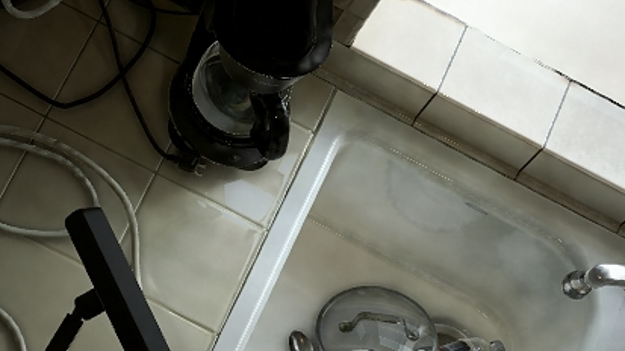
Give me the range from the camera to the white cable near (90, 165).
[1] 0.64 metres
[2] 1.25 metres
[3] 0.33 metres
[4] 2.44 metres
4
More than 1.3 metres between the camera and the metal spoon near (301, 345)?
[1] No
[2] Yes
2
What's the distance from my viewpoint to point (88, 223)?
[1] 2.02 metres
[2] 3.89 metres
1
Point (268, 268) is how far from the camera?
[1] 0.91 metres
[2] 0.55 metres
[3] 1.52 metres
[4] 2.53 metres
4
